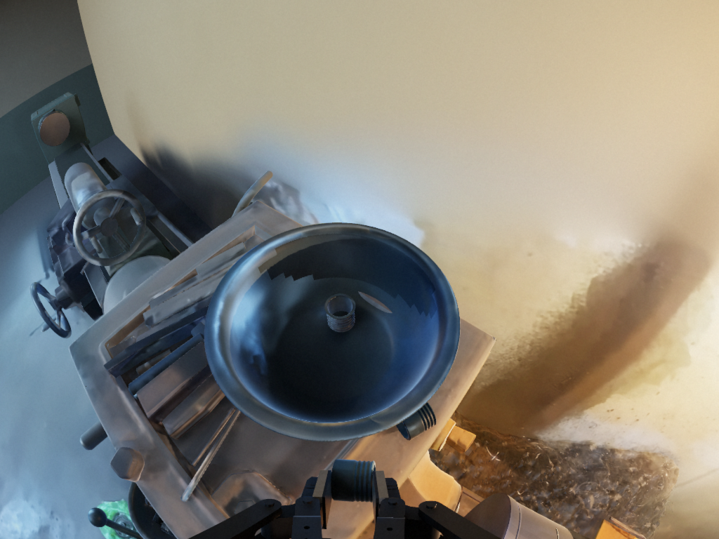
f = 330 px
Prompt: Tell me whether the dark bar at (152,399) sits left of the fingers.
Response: Yep

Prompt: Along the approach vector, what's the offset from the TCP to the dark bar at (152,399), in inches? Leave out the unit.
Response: 2.4

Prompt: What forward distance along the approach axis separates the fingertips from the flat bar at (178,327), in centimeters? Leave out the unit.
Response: 11.1

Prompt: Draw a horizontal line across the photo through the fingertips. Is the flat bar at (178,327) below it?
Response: Nope

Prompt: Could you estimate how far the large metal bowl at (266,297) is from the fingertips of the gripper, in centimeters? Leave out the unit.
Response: 19.7

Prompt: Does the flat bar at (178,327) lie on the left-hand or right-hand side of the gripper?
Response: left

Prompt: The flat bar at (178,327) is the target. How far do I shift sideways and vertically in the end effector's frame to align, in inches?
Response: 6.9 to the left and 3.6 up

